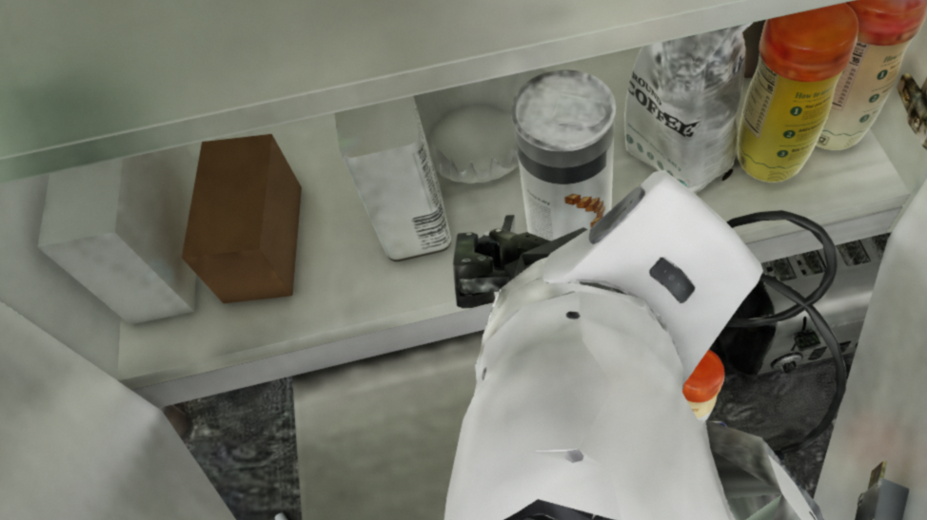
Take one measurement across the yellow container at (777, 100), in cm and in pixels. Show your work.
Actual span ≈ 7.3 cm
Edge pixels: (743, 105), (821, 131)
Apparent span = √((821 − 743)² + (131 − 105)²) = 82 px
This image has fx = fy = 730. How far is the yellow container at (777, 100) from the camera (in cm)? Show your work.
Distance = focal length × actual span / apparent span = 730 × 7.3 / 82 = 65.0 cm
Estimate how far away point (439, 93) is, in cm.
76.6
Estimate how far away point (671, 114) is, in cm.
62.7
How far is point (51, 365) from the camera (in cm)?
51.2
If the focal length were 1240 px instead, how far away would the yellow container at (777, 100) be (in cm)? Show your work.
Distance = focal length × actual span / apparent span = 1240 × 7.3 / 82 = 110.4 cm
